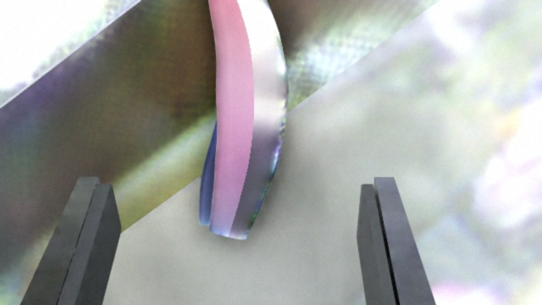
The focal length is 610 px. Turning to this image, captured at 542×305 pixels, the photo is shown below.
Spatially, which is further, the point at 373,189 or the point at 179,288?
the point at 179,288

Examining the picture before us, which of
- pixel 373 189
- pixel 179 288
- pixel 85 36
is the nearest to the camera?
pixel 373 189

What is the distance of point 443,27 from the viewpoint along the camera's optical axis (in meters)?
0.19

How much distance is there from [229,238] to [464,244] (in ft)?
0.25

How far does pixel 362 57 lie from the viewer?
0.616 ft

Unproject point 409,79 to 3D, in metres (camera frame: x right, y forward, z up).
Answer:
(0.043, 0.191, 0.023)

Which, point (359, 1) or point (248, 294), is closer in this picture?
point (359, 1)

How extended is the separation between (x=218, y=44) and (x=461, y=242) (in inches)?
4.01

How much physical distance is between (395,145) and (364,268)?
77 mm

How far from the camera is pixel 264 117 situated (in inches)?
6.89

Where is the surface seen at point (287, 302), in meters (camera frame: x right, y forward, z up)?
(0.006, 0.205, -0.050)

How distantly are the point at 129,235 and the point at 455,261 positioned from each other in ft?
0.35

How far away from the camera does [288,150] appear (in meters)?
0.20

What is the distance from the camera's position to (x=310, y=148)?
0.640 ft

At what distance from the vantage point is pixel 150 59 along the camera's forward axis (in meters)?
0.19

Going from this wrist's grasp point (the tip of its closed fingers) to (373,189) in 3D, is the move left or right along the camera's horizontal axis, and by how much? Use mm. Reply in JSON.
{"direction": "right", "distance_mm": 29}

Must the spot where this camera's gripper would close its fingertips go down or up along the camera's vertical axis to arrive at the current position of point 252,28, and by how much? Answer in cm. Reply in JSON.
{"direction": "up", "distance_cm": 4.6}

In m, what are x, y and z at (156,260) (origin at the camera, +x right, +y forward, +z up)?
(-0.038, 0.202, -0.036)

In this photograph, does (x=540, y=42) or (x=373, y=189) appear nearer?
(x=373, y=189)

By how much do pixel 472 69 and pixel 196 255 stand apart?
4.20 inches

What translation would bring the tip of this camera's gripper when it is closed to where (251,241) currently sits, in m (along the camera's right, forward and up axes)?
(0.001, 0.068, -0.017)

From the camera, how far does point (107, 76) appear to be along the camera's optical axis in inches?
7.44

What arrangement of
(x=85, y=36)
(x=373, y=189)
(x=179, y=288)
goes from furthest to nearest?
1. (x=179, y=288)
2. (x=85, y=36)
3. (x=373, y=189)

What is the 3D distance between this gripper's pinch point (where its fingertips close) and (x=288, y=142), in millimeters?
64

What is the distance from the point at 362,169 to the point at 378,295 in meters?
0.09

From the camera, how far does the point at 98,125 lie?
19.2 cm

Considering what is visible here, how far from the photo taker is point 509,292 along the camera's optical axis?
0.20 m
